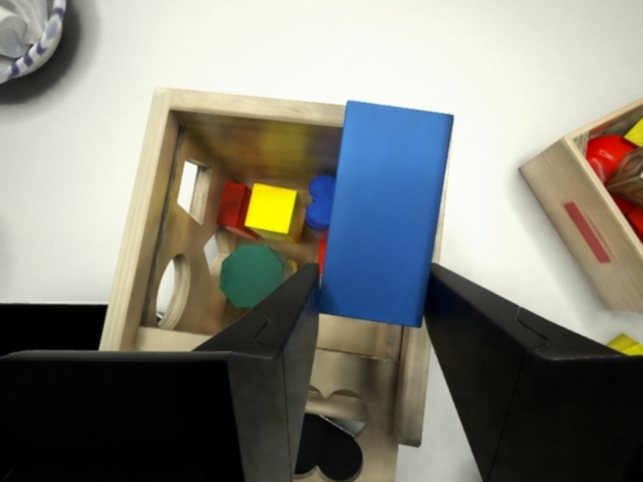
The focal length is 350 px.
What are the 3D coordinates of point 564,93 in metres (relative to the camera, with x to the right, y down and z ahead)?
(0.207, -0.125, 0.300)

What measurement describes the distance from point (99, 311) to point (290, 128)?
193 mm

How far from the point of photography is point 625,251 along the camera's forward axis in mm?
229

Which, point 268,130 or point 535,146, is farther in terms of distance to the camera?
point 535,146

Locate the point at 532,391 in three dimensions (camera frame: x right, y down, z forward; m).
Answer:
(0.035, 0.025, 0.058)

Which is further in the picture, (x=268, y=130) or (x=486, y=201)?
(x=486, y=201)

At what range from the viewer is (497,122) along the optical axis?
0.985ft

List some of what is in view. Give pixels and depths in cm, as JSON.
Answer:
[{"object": "wooden box", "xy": [572, 207], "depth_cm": 25.5}, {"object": "blue block", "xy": [362, 239], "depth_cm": 9.8}]

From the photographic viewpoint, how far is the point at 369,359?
156 millimetres

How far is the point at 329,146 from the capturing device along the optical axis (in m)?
0.180

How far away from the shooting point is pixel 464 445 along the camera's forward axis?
269 mm

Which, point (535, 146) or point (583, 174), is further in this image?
point (535, 146)

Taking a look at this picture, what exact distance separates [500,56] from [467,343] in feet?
1.045

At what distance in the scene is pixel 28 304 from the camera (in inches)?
7.65

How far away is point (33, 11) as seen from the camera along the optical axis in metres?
0.319

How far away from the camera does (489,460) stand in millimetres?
72

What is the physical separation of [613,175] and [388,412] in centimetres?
22.6

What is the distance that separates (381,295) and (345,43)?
0.962ft
